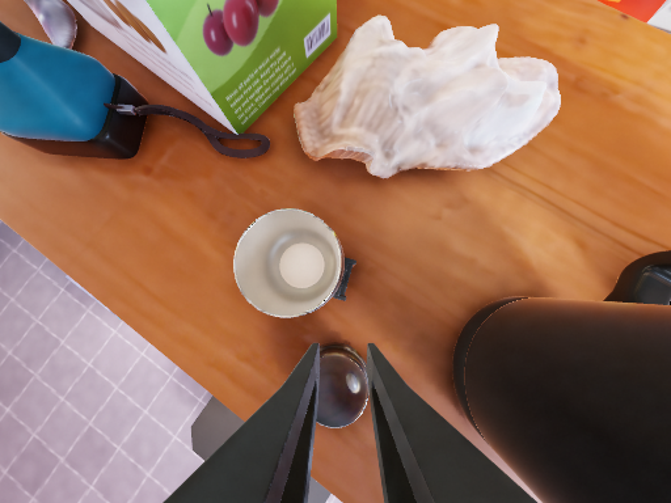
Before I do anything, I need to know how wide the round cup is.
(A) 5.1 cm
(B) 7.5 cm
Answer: (B)
